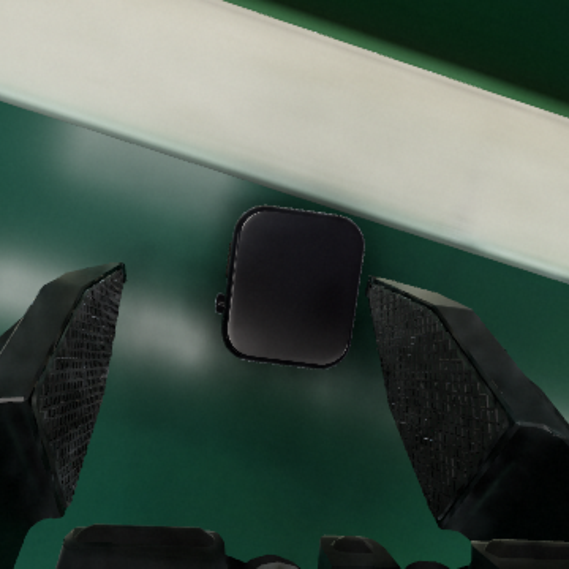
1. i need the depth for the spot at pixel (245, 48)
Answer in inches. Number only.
5.0
